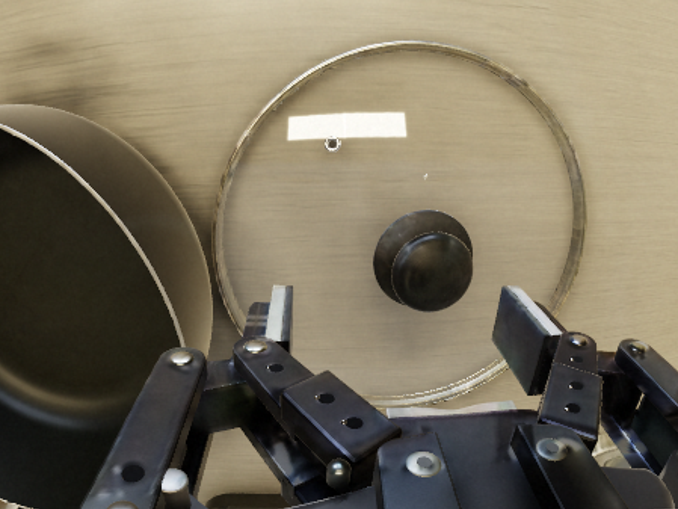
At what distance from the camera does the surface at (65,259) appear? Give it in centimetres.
27.9
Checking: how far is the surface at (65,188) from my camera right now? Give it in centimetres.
26.3
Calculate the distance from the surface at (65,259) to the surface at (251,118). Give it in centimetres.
15.6
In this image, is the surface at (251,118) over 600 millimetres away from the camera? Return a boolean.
false
